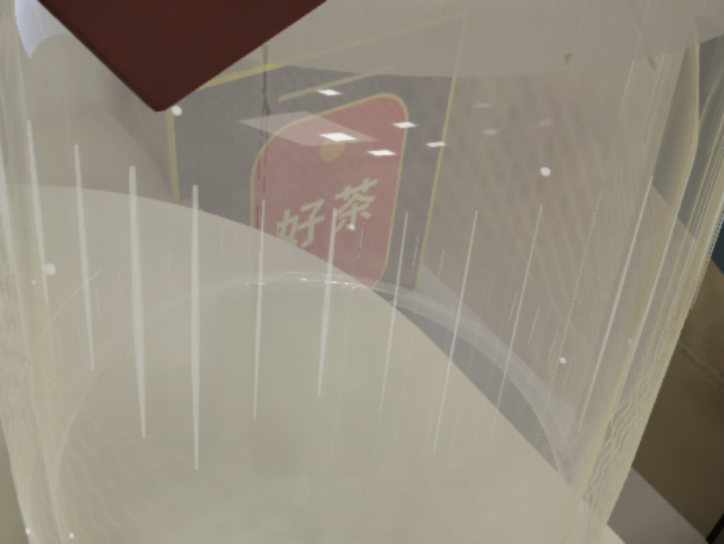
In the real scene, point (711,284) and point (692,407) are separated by 4.5 in, point to point.
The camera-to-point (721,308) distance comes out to 25.7 in.
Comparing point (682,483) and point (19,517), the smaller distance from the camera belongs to point (19,517).
